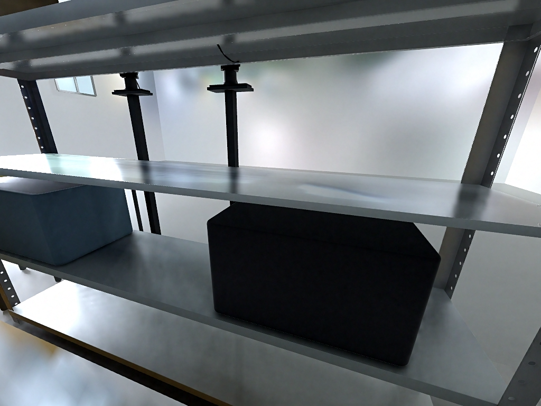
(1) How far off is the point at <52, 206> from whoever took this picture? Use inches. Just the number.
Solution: 31.9
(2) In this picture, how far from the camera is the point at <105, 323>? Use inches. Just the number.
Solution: 41.3
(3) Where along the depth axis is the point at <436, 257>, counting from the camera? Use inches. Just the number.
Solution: 16.6
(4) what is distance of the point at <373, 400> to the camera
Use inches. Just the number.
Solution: 30.1
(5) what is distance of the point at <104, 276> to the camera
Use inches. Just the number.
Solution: 31.8
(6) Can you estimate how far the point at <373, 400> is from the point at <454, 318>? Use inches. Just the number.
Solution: 16.7
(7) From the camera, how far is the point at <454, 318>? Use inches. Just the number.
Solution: 25.6
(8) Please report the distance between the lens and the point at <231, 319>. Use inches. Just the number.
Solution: 24.9
